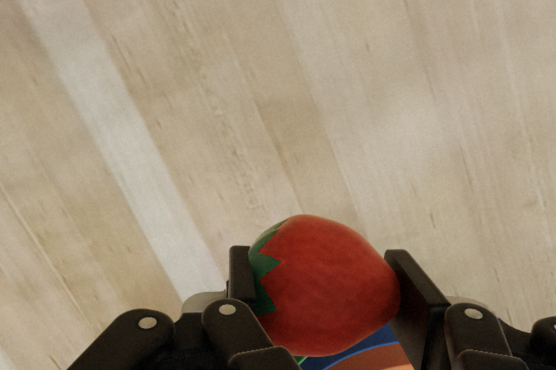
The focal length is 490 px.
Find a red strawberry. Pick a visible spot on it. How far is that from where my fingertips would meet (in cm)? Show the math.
Where the fingertips would meet: at (315, 270), depth ≈ 16.5 cm
Red strawberry: at (296, 279), depth ≈ 13.4 cm
Forward = object depth − fingertip depth = 13.4 − 16.5 = -3.1 cm
Right of the fingertips ≈ -1.0 cm
Down from the fingertips ≈ -0.2 cm
Straight-line distance = √(forward² + right² + down²) = √((-3.1)² + (-1.0)² + (-0.2)²) = 3.3 cm
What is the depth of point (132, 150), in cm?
23.9
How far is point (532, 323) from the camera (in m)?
0.275
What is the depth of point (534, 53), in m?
0.227
